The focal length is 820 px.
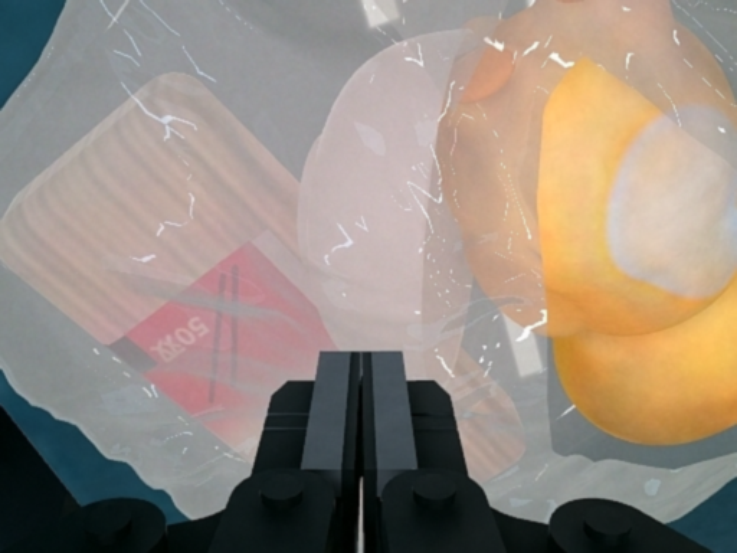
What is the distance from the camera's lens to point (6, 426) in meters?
0.705

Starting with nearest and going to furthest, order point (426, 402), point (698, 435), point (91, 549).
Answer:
point (91, 549), point (426, 402), point (698, 435)

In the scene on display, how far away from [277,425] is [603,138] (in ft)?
0.508

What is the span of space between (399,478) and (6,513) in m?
0.604

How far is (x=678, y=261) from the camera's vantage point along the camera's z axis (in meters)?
0.264

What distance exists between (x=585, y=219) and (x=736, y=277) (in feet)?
0.256

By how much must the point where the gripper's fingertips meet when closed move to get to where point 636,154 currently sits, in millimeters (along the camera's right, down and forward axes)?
(78, -59, 103)

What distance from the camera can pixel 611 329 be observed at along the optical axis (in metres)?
0.293

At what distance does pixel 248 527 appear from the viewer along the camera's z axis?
3.47 inches

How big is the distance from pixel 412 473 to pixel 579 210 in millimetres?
162

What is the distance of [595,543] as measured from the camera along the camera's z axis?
0.281ft

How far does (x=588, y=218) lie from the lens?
0.244 meters

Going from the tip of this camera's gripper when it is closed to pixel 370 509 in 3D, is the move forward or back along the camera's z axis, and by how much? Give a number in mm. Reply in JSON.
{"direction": "back", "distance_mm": 30}

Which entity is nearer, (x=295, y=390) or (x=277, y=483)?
(x=277, y=483)

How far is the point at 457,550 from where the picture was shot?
0.085 m

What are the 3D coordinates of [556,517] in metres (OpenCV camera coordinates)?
(0.021, 0.026, 0.090)

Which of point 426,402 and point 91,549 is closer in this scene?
point 91,549

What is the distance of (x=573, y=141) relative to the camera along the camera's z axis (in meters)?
0.236

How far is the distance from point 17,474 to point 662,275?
0.555m

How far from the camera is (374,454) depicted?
0.103 meters

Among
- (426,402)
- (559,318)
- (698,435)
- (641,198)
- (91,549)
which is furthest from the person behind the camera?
(698,435)

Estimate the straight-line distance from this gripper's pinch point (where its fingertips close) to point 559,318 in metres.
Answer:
0.176

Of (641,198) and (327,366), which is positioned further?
(641,198)

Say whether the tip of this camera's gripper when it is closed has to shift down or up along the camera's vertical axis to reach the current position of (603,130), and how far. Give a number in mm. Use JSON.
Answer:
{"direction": "up", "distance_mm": 65}

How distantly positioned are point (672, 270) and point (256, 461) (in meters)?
0.196

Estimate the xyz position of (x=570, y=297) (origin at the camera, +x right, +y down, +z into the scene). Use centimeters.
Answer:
(7.0, 0.7, 28.3)

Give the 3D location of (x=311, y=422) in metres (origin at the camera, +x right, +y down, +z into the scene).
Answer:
(-0.008, 0.020, 0.111)
